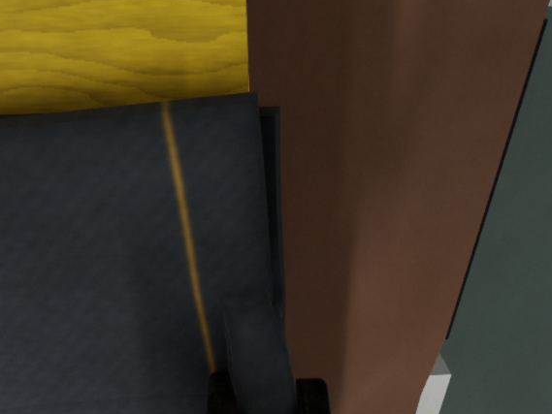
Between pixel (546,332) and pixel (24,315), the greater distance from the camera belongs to pixel (546,332).
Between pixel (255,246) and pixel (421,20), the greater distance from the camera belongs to pixel (421,20).
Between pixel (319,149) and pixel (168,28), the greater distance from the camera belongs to pixel (319,149).
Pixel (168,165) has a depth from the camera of 10.7 cm.
